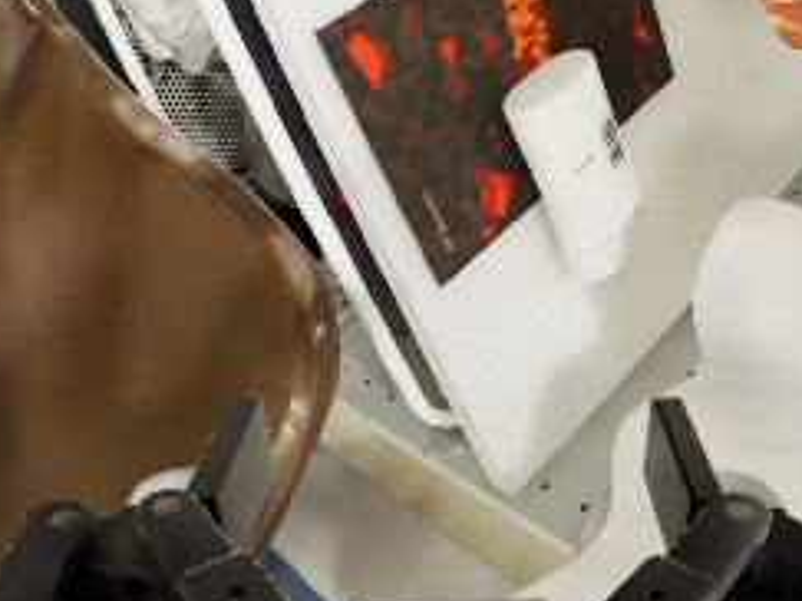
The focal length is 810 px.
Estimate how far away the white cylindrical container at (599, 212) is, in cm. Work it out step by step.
Physical span ~ 11.6 cm
Opposite edges: (541, 62), (613, 270)
Apparent span = sqrt((613 - 541)**2 + (270 - 62)**2) = 220 px
Depth = focal length * physical span / apparent span = 810 * 11.6 / 220 = 42.7 cm
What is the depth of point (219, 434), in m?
0.15
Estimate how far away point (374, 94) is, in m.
0.35
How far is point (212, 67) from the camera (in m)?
0.60
